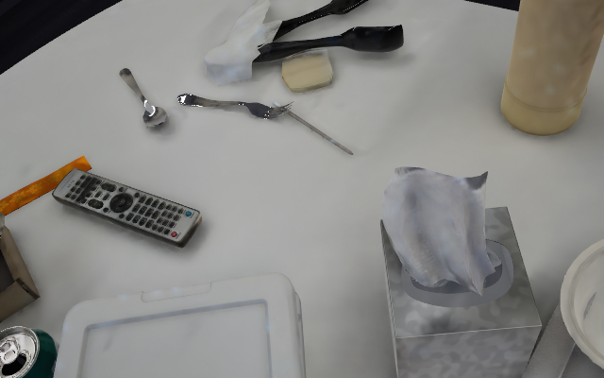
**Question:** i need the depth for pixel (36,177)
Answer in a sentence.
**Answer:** From where the picture was taken, pixel (36,177) is about 800 mm away.

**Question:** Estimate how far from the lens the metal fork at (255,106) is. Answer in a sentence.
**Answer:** Relative to the camera, the metal fork at (255,106) sits at a depth of 807 mm.

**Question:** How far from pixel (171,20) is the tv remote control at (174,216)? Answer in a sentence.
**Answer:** distance from the tv remote control at (174,216) to pixel (171,20) is roughly 423 mm

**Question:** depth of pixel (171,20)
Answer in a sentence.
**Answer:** In this image, the depth of pixel (171,20) is roughly 974 mm.

